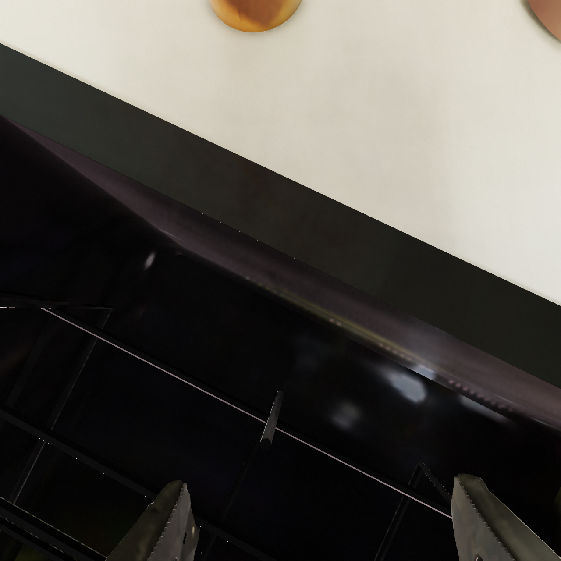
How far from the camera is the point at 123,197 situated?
18.9cm

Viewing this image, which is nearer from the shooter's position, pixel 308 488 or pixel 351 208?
pixel 351 208

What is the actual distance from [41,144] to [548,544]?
0.371 m

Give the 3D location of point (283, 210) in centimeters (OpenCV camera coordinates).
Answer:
(0.1, -2.1, 11.9)

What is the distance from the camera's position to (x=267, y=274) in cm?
20.4

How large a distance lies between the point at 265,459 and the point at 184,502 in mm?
213

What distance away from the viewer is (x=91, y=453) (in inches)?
4.73

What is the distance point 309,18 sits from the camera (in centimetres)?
12.6

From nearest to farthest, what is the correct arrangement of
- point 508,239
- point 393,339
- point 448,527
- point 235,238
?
point 508,239, point 235,238, point 393,339, point 448,527

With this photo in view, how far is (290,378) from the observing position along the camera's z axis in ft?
0.947

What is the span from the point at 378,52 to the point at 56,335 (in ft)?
0.699

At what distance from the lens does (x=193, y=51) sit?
0.127 metres

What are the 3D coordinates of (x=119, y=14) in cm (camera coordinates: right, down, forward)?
(-5.3, -8.7, 13.0)

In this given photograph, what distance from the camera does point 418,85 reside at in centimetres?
12.2

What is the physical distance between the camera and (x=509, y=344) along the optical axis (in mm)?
112

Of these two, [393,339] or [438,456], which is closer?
[393,339]

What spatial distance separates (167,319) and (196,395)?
6.1 centimetres

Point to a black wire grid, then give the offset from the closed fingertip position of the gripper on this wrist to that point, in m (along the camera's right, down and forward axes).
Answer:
(70, 447), offset (-0.072, 0.000, 0.028)
